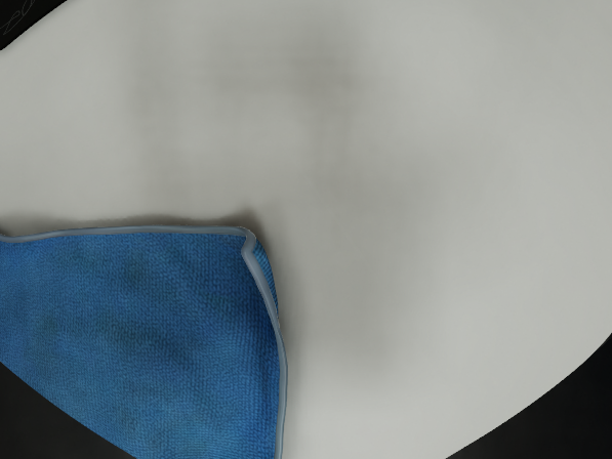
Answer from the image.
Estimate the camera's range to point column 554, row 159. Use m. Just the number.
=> 0.173
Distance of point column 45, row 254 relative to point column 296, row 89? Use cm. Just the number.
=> 15.0
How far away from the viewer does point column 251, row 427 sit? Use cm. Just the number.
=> 15.2
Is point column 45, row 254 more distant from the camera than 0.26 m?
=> No.
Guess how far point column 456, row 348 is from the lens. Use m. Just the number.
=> 0.163
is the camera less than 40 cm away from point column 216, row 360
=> Yes.
